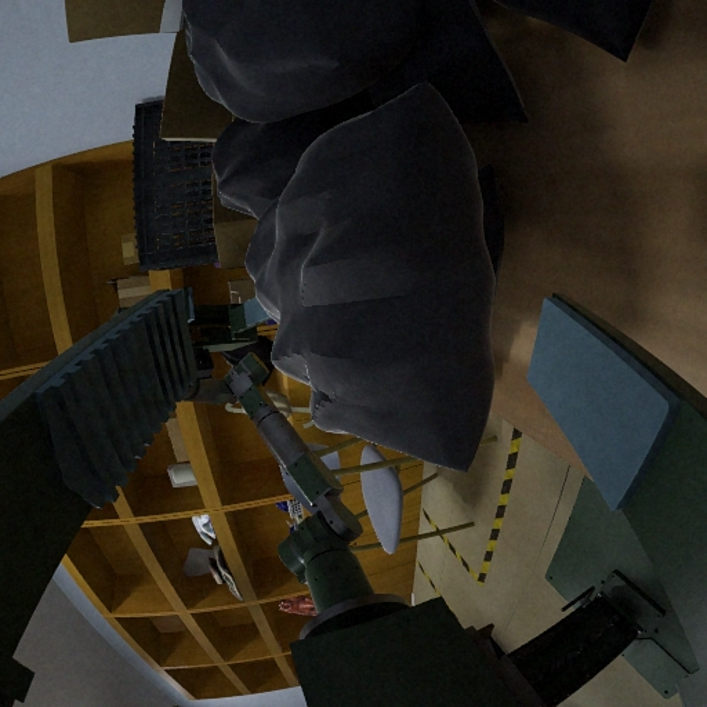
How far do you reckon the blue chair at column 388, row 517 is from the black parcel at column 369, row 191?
From the blue chair at column 388, row 517 to the black parcel at column 369, row 191 it is 128.5cm.

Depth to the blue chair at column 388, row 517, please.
The photo places the blue chair at column 388, row 517 at a depth of 121.5cm.

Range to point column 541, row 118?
The distance from the camera to point column 541, row 118 is 12.8cm.

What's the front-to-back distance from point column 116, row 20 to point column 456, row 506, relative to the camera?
The camera's distance to point column 456, row 506 is greater than its distance to point column 116, row 20 by 153.8cm.

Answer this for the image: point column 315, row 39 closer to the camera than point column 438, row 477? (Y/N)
Y

